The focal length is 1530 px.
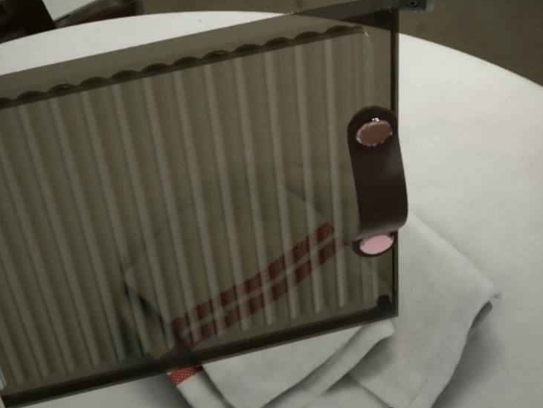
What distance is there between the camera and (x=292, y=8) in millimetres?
2331

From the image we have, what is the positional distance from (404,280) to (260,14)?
31.1 cm

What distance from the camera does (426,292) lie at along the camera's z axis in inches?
42.09

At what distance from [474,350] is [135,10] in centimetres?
79.6

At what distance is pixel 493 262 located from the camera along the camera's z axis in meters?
1.117

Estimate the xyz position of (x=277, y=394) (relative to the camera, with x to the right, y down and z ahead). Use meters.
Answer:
(0.004, 0.127, 1.018)

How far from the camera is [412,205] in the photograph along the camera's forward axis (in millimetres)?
1154

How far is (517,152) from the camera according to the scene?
46.44 inches

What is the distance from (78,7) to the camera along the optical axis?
1.738m

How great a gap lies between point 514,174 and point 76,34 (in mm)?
389

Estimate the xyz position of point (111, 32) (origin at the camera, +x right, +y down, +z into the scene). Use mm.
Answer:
(-134, -144, 1288)

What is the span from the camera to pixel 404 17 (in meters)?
2.301

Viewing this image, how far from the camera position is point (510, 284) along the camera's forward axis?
1104 mm

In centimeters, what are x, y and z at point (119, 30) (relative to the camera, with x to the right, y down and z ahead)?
(-12.7, -14.5, 128.8)

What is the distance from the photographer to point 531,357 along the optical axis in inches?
41.96
